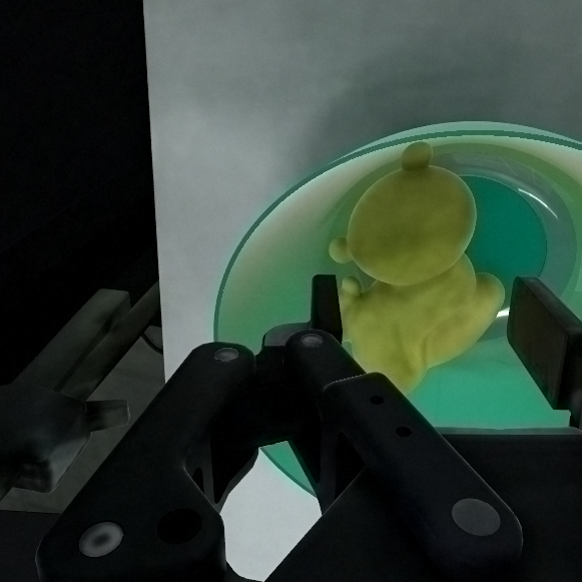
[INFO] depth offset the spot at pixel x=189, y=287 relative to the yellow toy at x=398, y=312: 7 centimetres
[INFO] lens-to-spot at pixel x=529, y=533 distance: 8 centimetres
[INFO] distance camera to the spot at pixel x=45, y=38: 72 centimetres
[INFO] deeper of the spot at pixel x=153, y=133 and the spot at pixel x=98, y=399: the spot at pixel x=98, y=399
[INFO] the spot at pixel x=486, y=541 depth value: 7 centimetres
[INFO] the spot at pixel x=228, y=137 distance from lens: 24 centimetres
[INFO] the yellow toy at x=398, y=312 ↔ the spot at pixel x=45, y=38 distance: 71 centimetres
